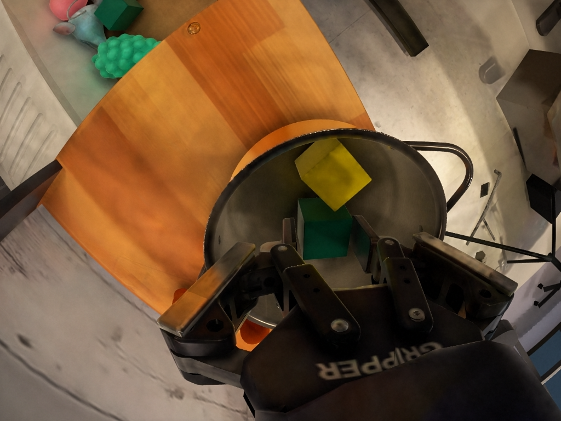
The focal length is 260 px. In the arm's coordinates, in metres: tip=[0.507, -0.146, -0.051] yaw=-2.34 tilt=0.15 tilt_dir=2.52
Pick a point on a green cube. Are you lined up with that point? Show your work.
Green cube: at (118, 15)
Going straight down, the gripper lands at: (317, 215)
Offset right in the image ≈ -0.161 m
Offset up in the image ≈ 0.167 m
Image right, in the arm's axes = (cos(yaw), sin(yaw)) = (cos(-2.34), sin(-2.34)) = (-0.696, -0.718)
Image up, in the arm's axes = (-sin(yaw), cos(yaw)) = (0.718, -0.696)
Move = offset right * image right + offset up * image up = -0.161 * (-0.696, -0.718) + 0.167 * (0.718, -0.696) = (0.232, -0.001) m
Target = tip + move = (0.507, -0.146) + (0.232, -0.001) = (0.739, -0.147) m
Length of the move = sqrt(0.232^2 + (-0.001)^2) = 0.232 m
Lined up (within 0.02 m)? 0.232 >= 0.02, so no
